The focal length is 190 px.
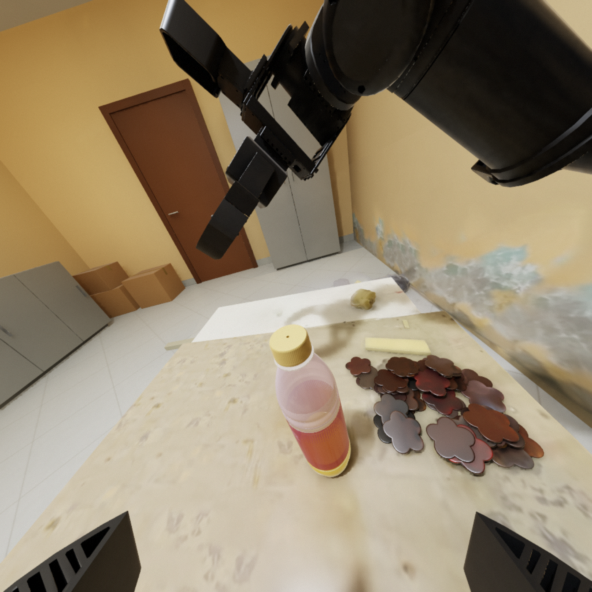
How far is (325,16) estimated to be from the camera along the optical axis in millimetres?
140

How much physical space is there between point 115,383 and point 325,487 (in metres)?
1.846

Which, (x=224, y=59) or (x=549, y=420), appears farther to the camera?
(x=549, y=420)

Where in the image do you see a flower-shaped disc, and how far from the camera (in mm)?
(380,406), 246 mm

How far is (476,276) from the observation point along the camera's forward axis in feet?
2.991

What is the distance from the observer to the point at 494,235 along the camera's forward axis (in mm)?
789

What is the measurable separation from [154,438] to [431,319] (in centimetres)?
51.5

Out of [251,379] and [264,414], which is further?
[251,379]

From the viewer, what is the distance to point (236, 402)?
31.5 centimetres

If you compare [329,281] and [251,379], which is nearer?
[251,379]

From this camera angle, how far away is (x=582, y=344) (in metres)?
0.585

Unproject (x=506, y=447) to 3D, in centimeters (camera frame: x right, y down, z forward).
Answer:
(21.0, 15.1, 19.1)

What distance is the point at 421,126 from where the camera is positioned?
107.0 cm

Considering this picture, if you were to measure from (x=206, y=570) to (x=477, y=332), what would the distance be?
127.9 cm

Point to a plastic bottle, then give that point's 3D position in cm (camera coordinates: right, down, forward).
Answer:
(320, 440), at (2.1, 12.4, 16.3)

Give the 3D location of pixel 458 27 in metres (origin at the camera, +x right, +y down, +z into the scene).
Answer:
(0.109, -0.181, 0.128)

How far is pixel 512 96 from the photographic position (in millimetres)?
143

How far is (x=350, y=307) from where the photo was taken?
0.459 meters

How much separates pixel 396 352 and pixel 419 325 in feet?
0.285
